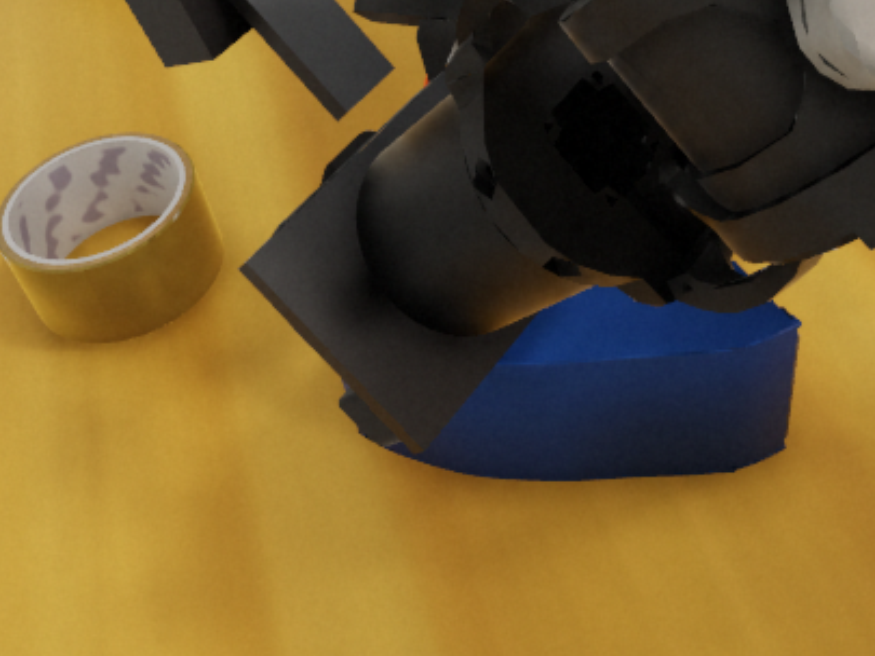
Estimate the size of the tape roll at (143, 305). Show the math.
True size ≈ 8.8 cm
Edges: (19, 284), (205, 192)
Apparent size = √((205 - 19)² + (284 - 192)²) = 208 px
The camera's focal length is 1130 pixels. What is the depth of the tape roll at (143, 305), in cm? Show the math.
Depth = focal length · true size / apparent size = 1130 · 8.8 / 208 = 47.8 cm
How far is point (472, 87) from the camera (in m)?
0.234
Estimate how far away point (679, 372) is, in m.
0.348
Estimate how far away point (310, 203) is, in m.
0.286
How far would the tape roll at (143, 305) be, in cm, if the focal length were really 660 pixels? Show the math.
Depth = focal length · true size / apparent size = 660 · 8.8 / 208 = 27.9 cm
